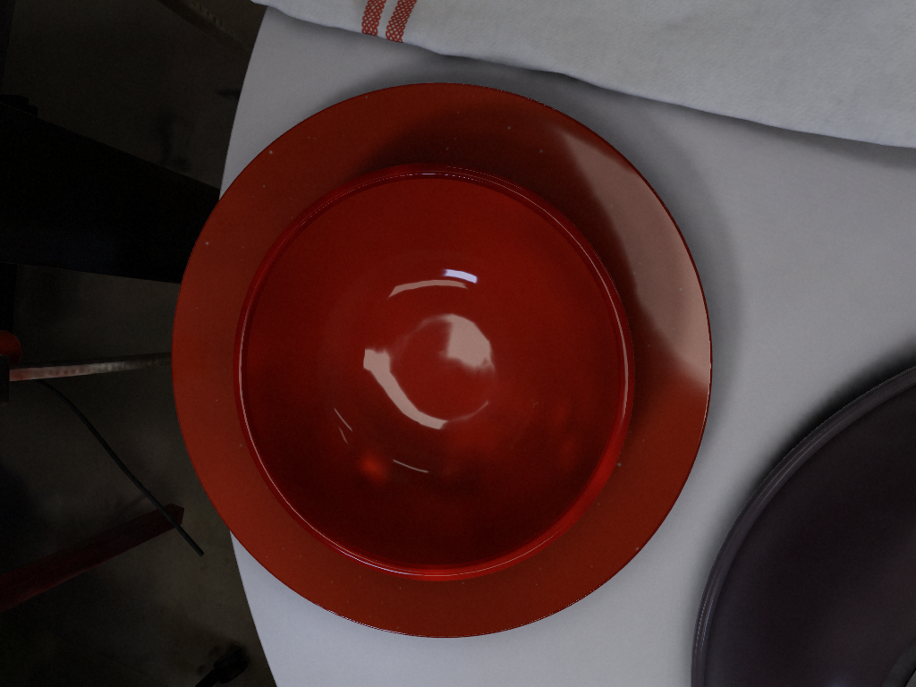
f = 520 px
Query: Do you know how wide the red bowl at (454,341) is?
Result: about 16.3 centimetres
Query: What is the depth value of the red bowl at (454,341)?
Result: about 25.0 centimetres
